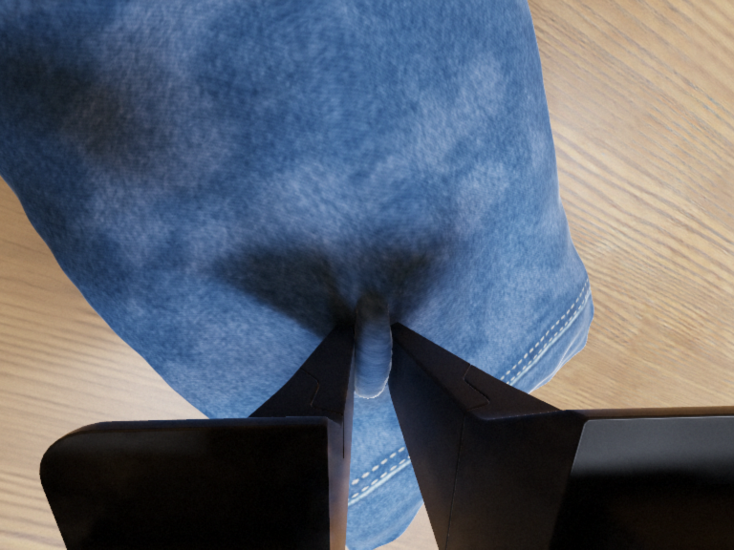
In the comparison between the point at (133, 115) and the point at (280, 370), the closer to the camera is the point at (133, 115).
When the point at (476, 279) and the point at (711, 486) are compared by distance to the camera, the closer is the point at (711, 486).
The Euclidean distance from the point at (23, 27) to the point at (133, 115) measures 3.0 cm.
